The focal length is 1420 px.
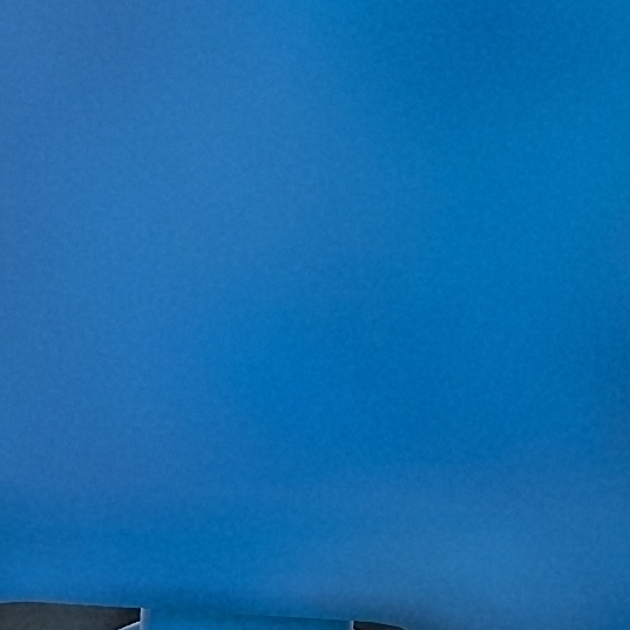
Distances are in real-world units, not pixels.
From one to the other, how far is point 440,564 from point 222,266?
0.059 ft

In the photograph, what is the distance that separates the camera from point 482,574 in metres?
0.070

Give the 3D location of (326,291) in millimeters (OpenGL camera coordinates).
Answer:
(1, 1, -68)

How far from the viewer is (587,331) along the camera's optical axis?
0.226ft

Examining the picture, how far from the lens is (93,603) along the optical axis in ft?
0.235

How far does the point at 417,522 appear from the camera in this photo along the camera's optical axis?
6.9 cm

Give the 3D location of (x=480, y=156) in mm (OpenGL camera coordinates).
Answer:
(8, 8, -68)

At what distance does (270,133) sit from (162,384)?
0.013 meters

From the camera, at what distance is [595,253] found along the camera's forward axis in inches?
2.71

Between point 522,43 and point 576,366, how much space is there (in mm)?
16

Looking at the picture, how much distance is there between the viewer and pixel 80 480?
6.8 cm

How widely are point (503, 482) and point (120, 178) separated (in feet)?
0.078

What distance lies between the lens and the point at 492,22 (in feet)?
0.222

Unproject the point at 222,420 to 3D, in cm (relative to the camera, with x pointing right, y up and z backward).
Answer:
(-0.4, -0.5, -6.9)

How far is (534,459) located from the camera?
6.9 cm

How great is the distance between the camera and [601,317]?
0.226ft
